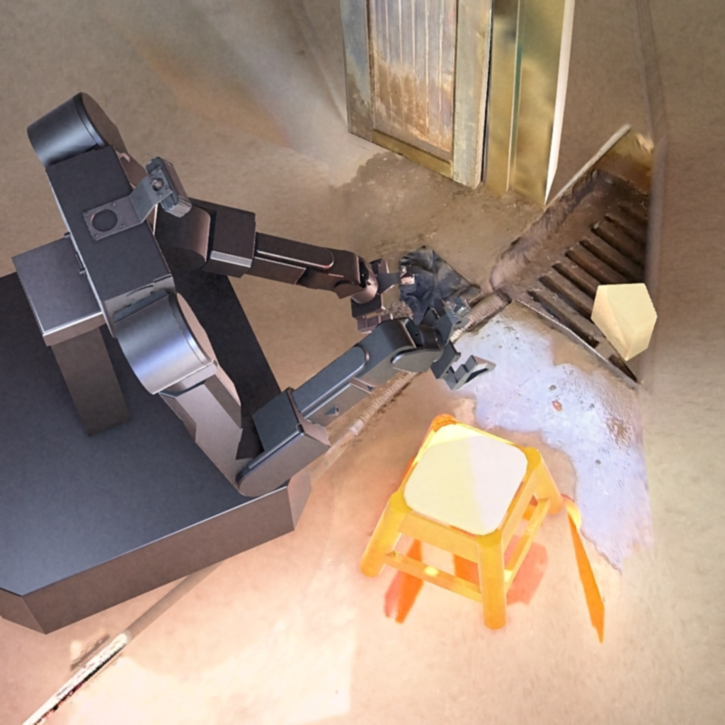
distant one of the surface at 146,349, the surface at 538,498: surface at 538,498
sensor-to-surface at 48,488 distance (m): 2.82
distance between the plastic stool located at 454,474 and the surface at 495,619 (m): 0.31
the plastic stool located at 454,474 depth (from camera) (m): 2.78
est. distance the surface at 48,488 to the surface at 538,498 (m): 0.87
